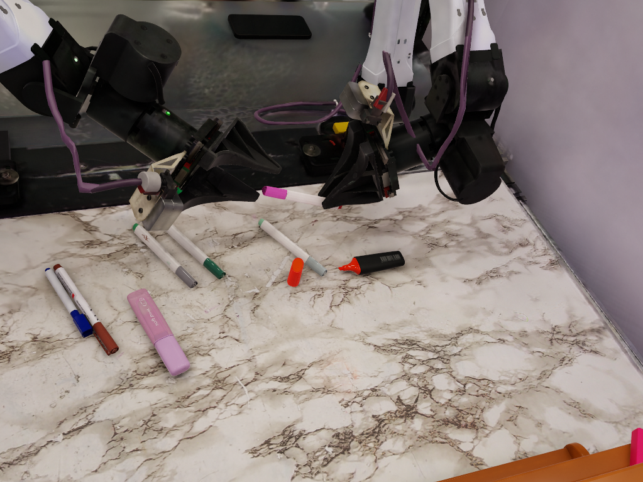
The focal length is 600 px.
est. distance the pink highlighter pen at (149, 317) to the phone at (280, 25): 72.3 centimeters
d(the brown capped white pen at (70, 286), the grey capped white pen at (293, 250)): 28.6 centimeters
closer one (the grey capped white pen at (293, 250), the phone at (280, 25)): the grey capped white pen
the point at (536, 54)–the point at (57, 322) distance: 83.4 centimeters
lens-to-brown capped white pen at (70, 286) distance: 72.2 centimeters
